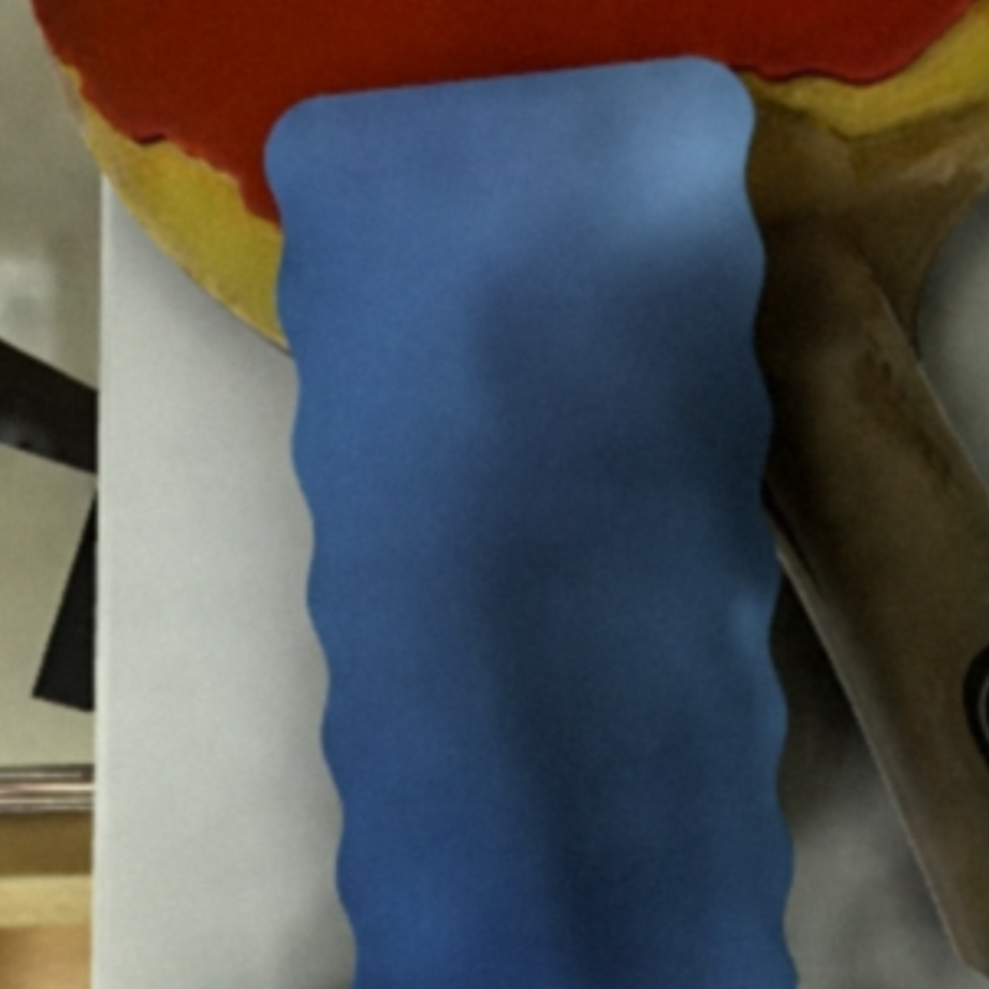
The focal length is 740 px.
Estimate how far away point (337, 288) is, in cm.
7.9
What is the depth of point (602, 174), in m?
0.076
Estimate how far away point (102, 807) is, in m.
0.108
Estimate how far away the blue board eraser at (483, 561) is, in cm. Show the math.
Physical size ~ 5.1 cm
Edge pixels: (306, 574), (773, 541)
Size in the image = sqrt((773 - 306)**2 + (574 - 541)**2) = 468 px
Depth = focal length * physical size / size in the image = 740 * 5.1 / 468 = 8.1 cm
